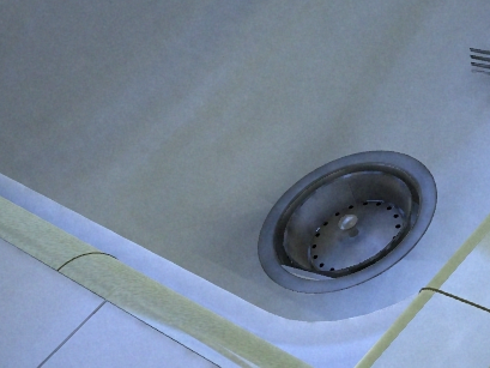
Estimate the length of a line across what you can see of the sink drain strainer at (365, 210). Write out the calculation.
Real span: about 10.5 cm
Edges: (264, 271), (429, 172)
Span in the image = sqrt((429 - 264)^2 + (271 - 172)^2) = 192 px
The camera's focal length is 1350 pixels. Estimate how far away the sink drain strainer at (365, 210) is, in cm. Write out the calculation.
Distance = focal length * real span / span in the image = 1350 * 10.5 / 192 = 73.8 cm
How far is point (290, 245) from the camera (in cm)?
74.8
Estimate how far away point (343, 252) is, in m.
0.74
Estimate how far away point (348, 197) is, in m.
0.77
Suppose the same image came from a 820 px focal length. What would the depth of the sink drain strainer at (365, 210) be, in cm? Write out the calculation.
Distance = focal length * real span / span in the image = 820 * 10.5 / 192 = 44.8 cm
